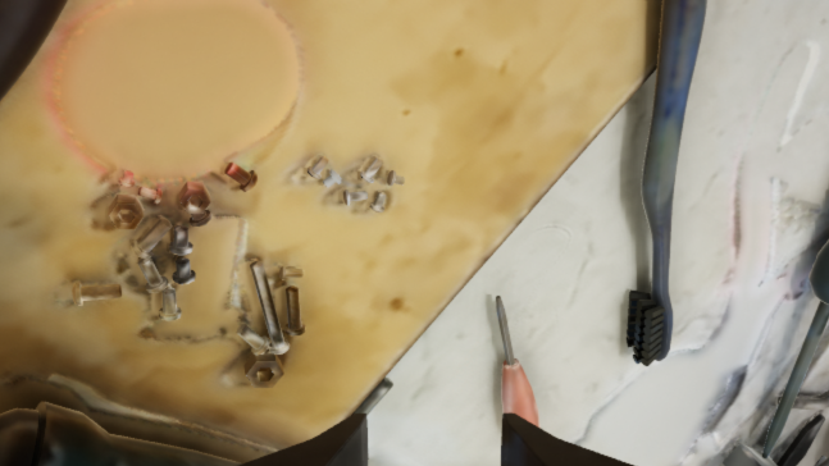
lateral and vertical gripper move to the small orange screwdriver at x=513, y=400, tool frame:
2.8 cm right and 4.7 cm down
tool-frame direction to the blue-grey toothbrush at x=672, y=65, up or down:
up
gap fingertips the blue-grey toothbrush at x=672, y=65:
13.0 cm
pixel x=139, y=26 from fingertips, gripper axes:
7.4 cm left, 8.3 cm up and 5.9 cm forward
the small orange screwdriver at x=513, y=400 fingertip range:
11.6 cm
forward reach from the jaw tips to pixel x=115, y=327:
6.7 cm
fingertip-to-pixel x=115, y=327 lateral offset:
9.4 cm left
